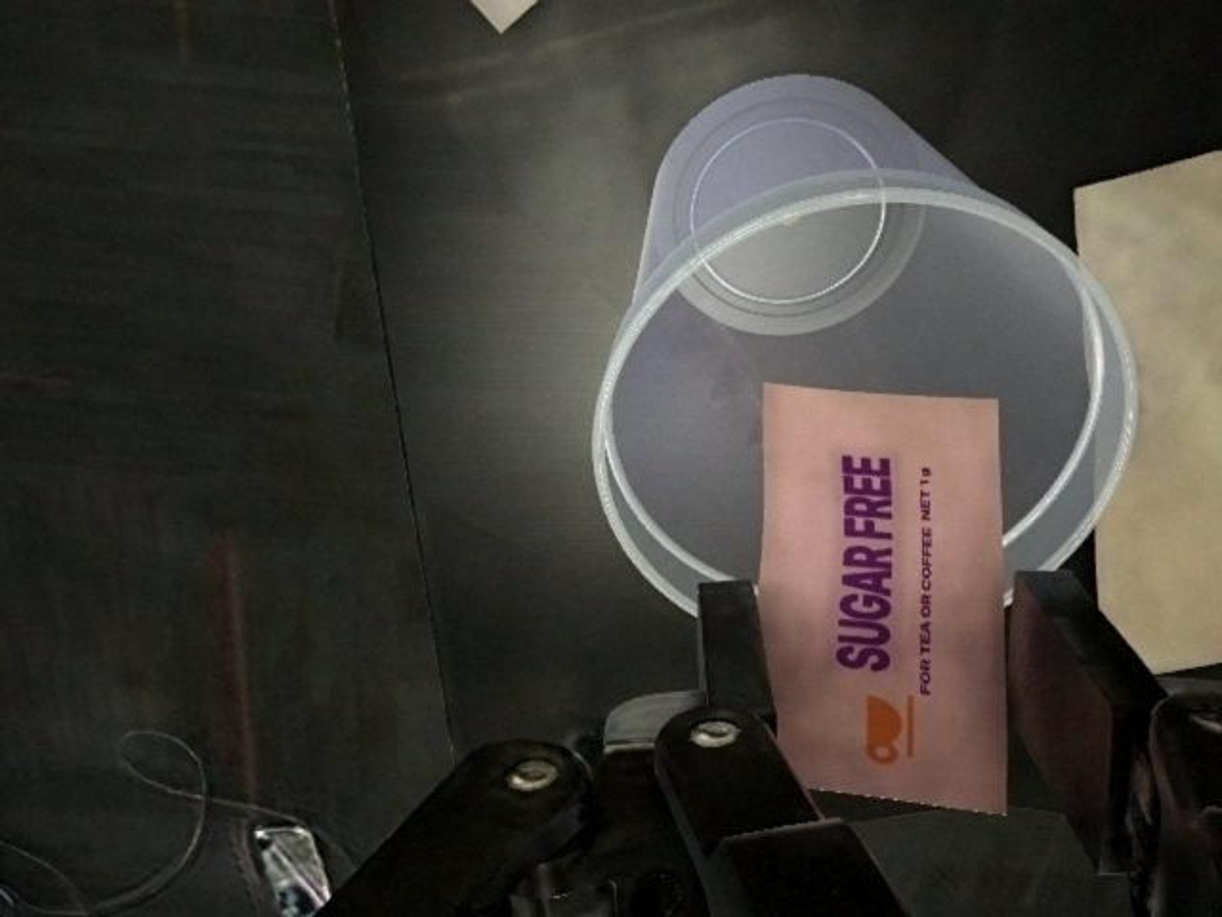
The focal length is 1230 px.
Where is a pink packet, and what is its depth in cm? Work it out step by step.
Position in the image: (833, 589)
Edges: (881, 393), (881, 798)
Apparent span = 798 - 393 = 405 px
Actual span: about 6.0 cm
Depth = focal length * actual span / apparent span = 1230 * 6.0 / 405 = 18.2 cm
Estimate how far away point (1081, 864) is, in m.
1.899
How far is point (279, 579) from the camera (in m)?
1.631
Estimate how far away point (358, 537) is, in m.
1.591
